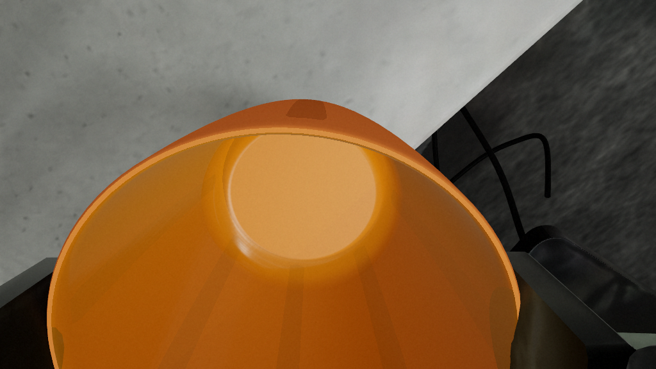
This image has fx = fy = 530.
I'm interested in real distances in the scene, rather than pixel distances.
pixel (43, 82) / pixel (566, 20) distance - 1.060 m.
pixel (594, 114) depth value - 1.116 m.
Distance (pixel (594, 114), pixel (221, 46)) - 1.106 m.
